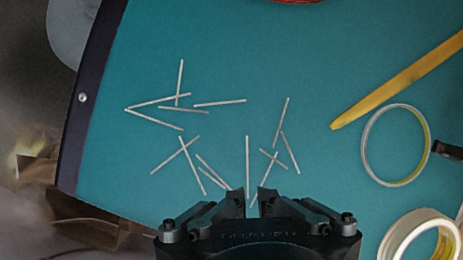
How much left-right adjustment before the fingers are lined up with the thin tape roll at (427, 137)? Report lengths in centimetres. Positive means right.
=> 18.2
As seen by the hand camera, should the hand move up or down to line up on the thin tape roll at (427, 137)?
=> up
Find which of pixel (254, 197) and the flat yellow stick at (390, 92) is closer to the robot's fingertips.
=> pixel (254, 197)
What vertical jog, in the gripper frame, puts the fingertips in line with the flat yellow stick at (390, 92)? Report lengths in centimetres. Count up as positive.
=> 8.3
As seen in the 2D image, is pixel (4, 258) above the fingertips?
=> no
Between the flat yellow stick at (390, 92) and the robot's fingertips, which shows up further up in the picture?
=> the flat yellow stick at (390, 92)
